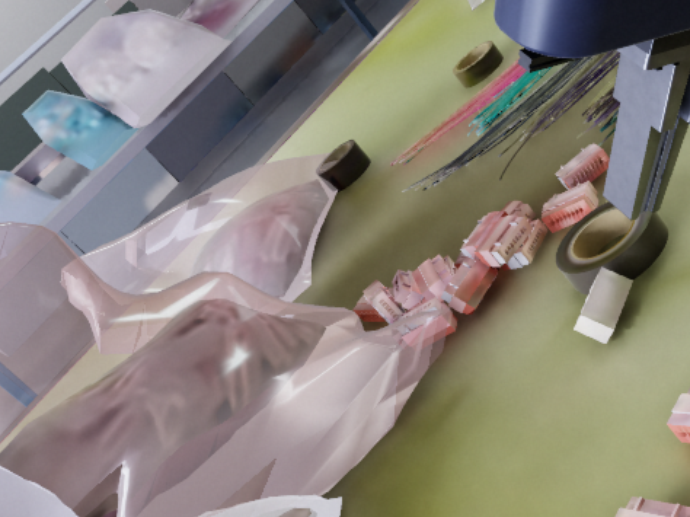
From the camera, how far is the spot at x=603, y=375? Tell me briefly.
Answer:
Around 17.1 inches.
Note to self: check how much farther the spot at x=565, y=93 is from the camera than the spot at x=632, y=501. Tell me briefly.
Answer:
The spot at x=565, y=93 is farther by 14.4 inches.
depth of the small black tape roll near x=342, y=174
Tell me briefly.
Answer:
Maybe 36.4 inches.
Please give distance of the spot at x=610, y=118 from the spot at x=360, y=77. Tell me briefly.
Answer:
Looks like 26.1 inches.
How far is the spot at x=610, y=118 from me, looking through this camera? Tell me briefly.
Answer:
That's 24.8 inches.
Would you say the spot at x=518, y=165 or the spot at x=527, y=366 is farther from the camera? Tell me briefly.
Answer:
The spot at x=518, y=165 sits farther back.
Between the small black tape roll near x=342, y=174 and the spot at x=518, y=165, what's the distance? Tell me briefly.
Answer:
It's about 10.8 inches.
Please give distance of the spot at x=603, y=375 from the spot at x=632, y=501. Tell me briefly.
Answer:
It's about 3.8 inches.
